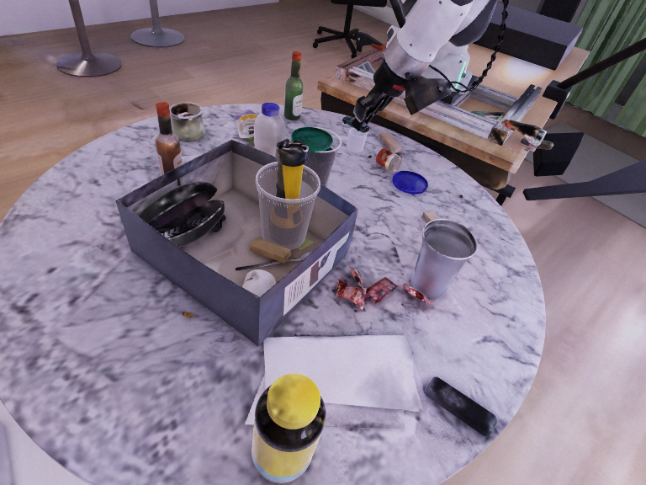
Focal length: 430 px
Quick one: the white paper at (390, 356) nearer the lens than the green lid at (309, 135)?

yes

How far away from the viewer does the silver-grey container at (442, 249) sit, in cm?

about 79.3 cm

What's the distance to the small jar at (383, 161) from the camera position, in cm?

about 104.5 cm

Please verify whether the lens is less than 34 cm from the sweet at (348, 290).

no

